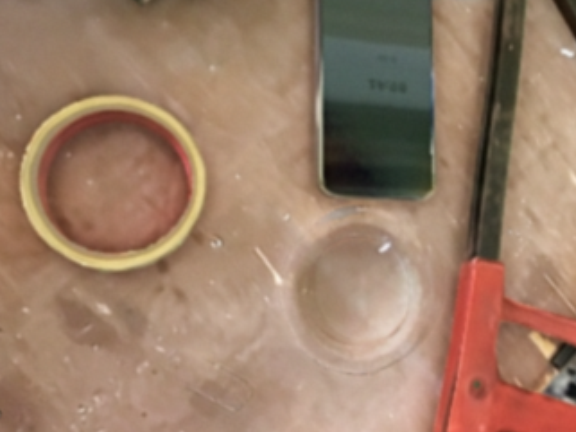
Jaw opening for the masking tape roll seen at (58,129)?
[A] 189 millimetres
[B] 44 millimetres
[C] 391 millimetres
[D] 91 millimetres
D
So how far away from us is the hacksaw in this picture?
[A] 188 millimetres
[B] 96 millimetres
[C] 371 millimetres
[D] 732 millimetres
C
